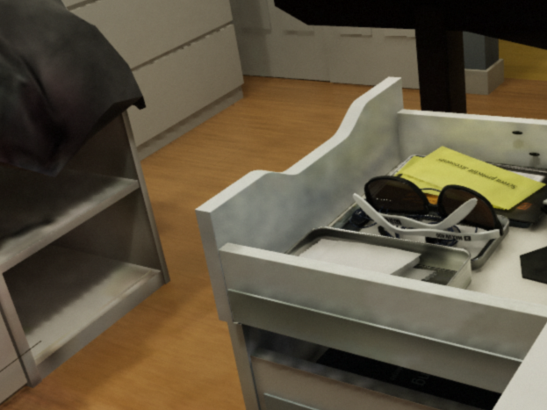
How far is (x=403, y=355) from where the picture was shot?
0.560m

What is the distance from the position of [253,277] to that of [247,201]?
67 millimetres

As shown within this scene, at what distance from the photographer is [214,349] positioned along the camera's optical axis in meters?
1.649

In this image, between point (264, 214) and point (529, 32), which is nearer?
point (264, 214)

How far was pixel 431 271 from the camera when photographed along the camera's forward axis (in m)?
0.651

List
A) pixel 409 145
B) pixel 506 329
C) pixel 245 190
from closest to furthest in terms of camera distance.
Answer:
pixel 506 329, pixel 245 190, pixel 409 145

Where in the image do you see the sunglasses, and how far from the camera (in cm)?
(403, 195), 72.3 cm

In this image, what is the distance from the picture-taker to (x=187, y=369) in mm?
1605

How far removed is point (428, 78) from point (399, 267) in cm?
61.0

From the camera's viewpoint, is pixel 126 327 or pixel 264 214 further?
pixel 126 327

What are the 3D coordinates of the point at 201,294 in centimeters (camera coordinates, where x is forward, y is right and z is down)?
(185.3, -16.6, 20.7)

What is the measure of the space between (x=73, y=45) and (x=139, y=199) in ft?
1.279

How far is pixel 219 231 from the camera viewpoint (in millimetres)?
633

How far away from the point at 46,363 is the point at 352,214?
1101mm

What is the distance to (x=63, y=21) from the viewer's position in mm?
1590

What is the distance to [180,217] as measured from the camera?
7.349 ft

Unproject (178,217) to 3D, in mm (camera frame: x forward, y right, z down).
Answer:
(2242, -262, 35)

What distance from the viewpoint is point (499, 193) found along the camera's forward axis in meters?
0.730

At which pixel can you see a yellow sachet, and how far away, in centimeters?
[434,166], 79.3 centimeters
